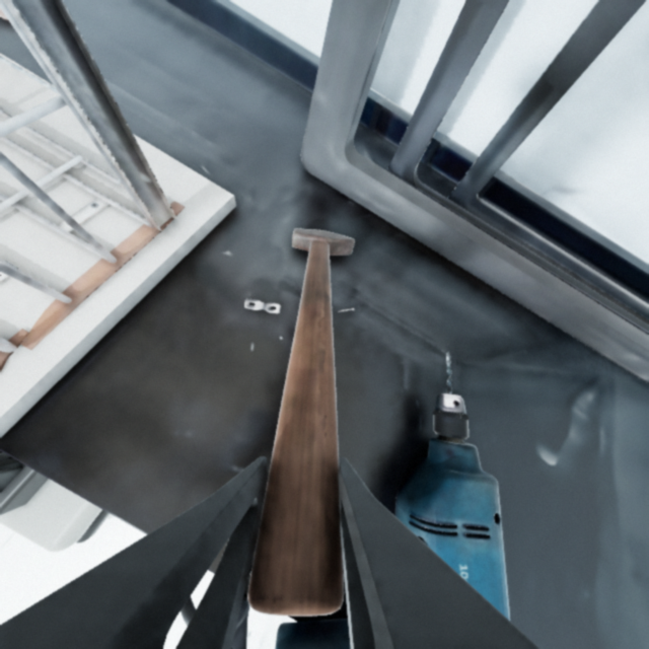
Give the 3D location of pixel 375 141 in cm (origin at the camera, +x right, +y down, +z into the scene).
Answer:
(8.7, -31.1, 39.0)

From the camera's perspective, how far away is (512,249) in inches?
12.52

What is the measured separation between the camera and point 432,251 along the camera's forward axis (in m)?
0.34

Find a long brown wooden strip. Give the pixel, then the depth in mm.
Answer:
(146, 233), 236 mm

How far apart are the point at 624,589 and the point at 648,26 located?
581mm

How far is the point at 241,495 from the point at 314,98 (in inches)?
14.76

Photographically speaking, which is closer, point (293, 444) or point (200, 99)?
point (293, 444)

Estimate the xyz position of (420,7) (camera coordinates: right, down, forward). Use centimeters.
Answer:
(12.0, -39.6, 28.7)

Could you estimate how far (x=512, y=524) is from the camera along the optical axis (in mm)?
241

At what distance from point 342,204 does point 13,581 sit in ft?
4.69

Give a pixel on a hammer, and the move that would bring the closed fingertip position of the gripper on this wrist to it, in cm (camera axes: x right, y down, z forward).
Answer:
(285,575), offset (-0.3, 1.7, -2.7)

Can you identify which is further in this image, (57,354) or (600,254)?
(600,254)

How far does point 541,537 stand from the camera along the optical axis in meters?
0.24

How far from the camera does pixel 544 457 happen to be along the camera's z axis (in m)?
0.27

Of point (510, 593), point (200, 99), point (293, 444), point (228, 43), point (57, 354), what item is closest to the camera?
point (293, 444)

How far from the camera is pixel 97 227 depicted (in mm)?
229

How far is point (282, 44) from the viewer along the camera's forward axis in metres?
0.36

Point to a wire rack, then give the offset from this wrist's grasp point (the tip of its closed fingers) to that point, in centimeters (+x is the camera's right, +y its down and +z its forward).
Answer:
(62, 160), offset (-26.8, -23.6, 14.3)

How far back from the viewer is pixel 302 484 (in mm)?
92

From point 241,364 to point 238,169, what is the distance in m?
0.26
